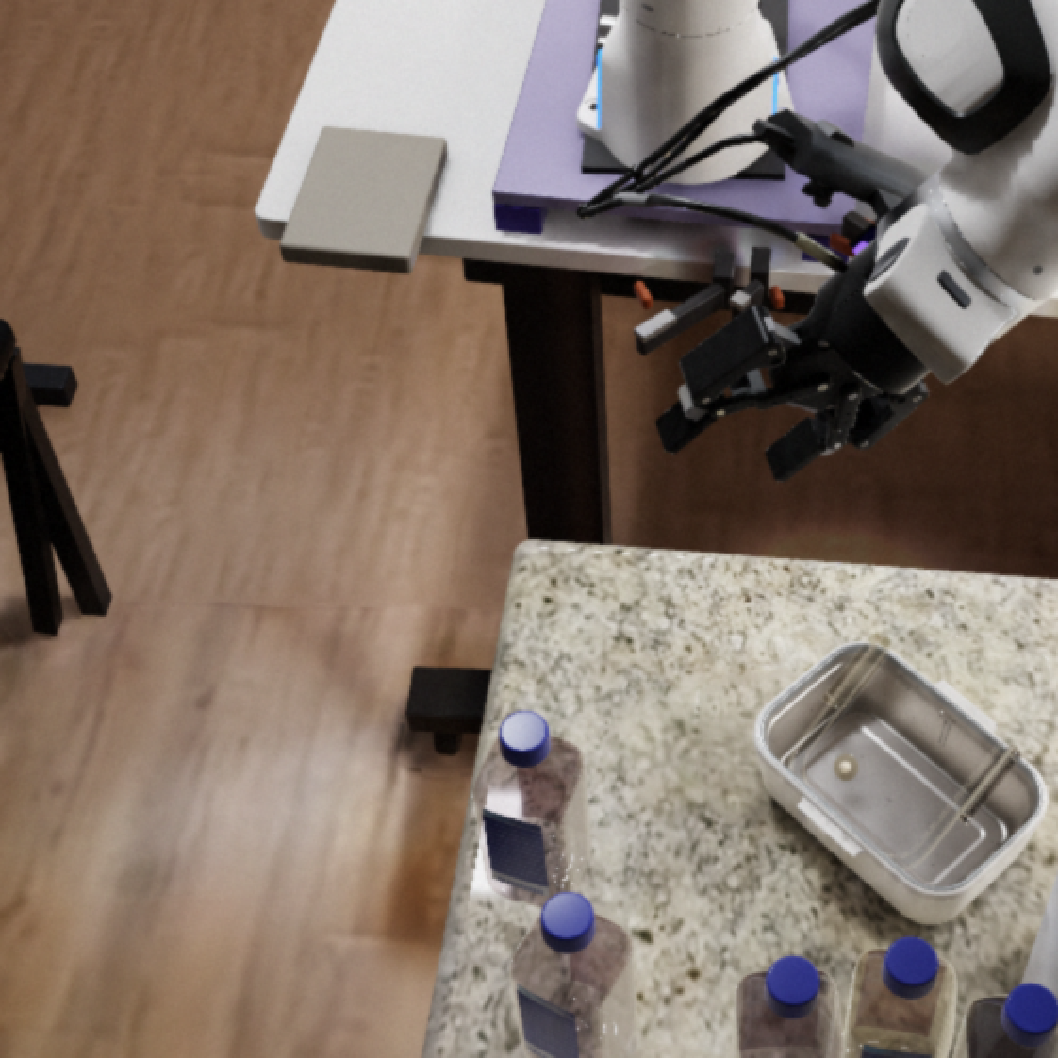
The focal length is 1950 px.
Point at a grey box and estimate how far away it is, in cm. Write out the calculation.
Position in the image: (346, 223)
Opposite edges: (303, 181), (427, 219)
Size in pixels = √((427 - 303)² + (219 - 181)²) = 130 px
Real size ≈ 11.4 cm
Depth = focal length · real size / size in pixels = 1950 · 11.4 / 130 = 171.0 cm
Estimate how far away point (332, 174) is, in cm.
165.3
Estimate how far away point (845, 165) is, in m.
1.03
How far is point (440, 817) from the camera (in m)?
2.33
